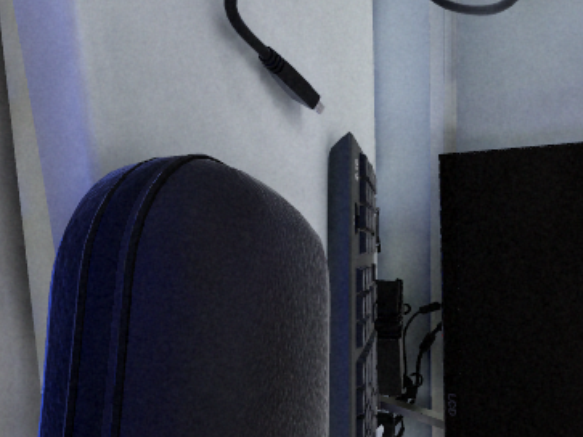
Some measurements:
Estimate how far from the lens the black storage case at (x=209, y=436) is.

The black storage case at (x=209, y=436) has a depth from the camera of 4.9 centimeters.

Any idea how far the spot at pixel (x=0, y=169) is from the black storage case at (x=209, y=436)?

Straight-line distance, the spot at pixel (x=0, y=169) to the black storage case at (x=209, y=436): 11.5 centimeters.

Could you estimate how much farther the spot at pixel (x=558, y=222) is from the camera than the spot at pixel (x=179, y=44)?

The depth of the spot at pixel (x=558, y=222) exceeds that of the spot at pixel (x=179, y=44) by 24.2 centimeters.

Estimate the real-world distance between the spot at pixel (x=558, y=222) and the spot at pixel (x=4, y=299).

A straight line from the spot at pixel (x=558, y=222) to the spot at pixel (x=4, y=299) would be 42.4 centimeters long.

Please determine how far apart the spot at pixel (x=228, y=140) and the spot at pixel (x=52, y=10) are.

A straight line from the spot at pixel (x=228, y=140) to the spot at pixel (x=52, y=10) would be 5.9 centimeters long.

Find the distance between the spot at pixel (x=228, y=140) and the camera.

The distance between the lens and the spot at pixel (x=228, y=140) is 12.9 centimeters.

The spot at pixel (x=85, y=386) closer than 3 centimeters to the lens? Return a boolean.

False

